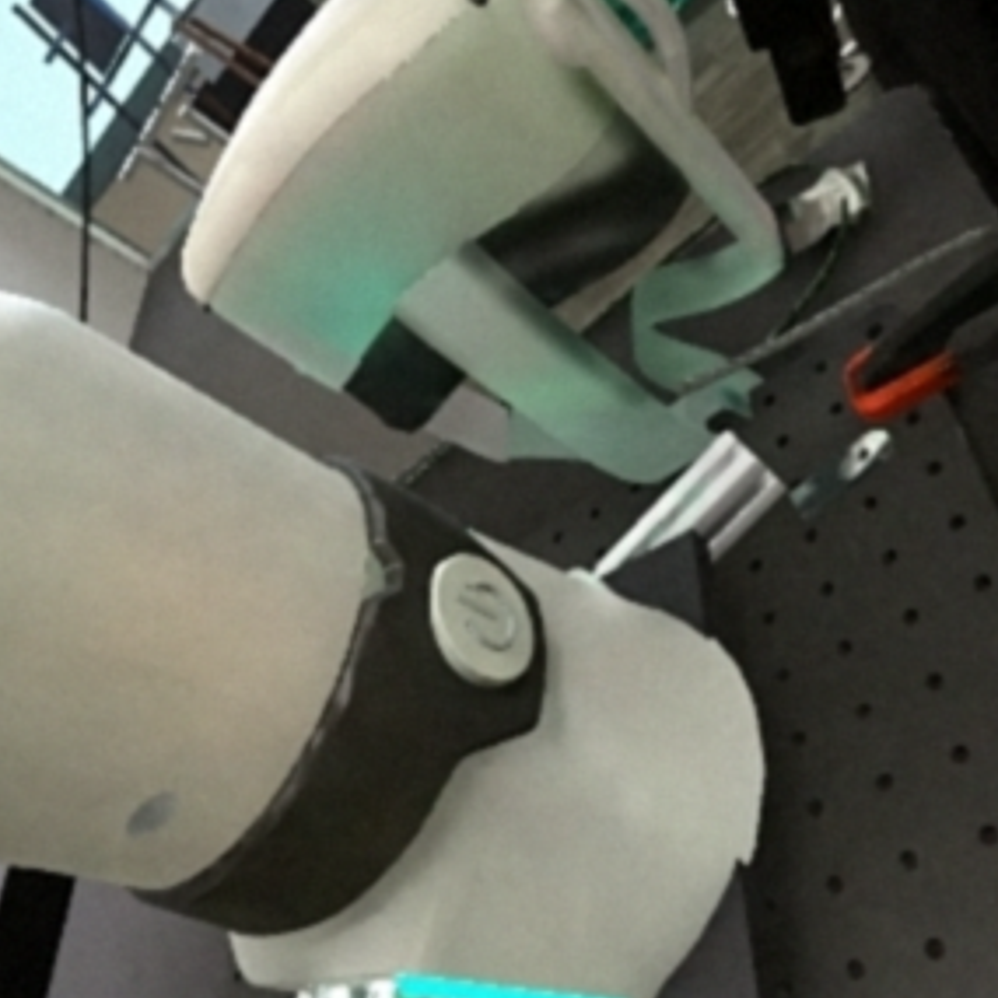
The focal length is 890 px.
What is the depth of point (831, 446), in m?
0.350
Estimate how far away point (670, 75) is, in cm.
30.2
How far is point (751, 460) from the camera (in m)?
0.339
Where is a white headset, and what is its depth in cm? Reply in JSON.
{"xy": [376, 148], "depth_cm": 26.6}
